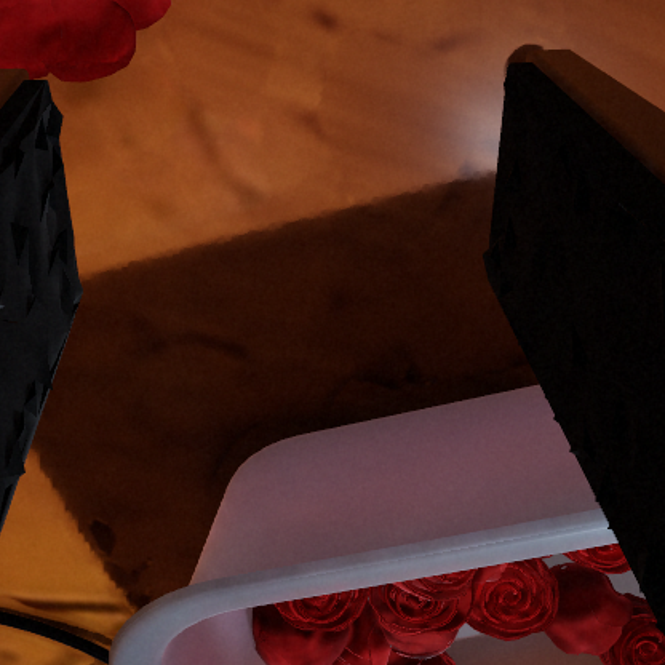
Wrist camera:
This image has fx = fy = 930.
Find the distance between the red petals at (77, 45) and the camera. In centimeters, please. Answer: 18.7cm
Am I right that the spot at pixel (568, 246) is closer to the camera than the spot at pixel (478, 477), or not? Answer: Yes
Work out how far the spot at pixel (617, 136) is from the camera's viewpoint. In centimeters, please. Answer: 6.5cm
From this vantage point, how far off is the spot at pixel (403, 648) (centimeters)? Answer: 32.6cm
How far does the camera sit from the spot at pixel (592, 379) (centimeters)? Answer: 6.5cm
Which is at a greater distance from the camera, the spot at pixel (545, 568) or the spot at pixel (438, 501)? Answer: The spot at pixel (545, 568)
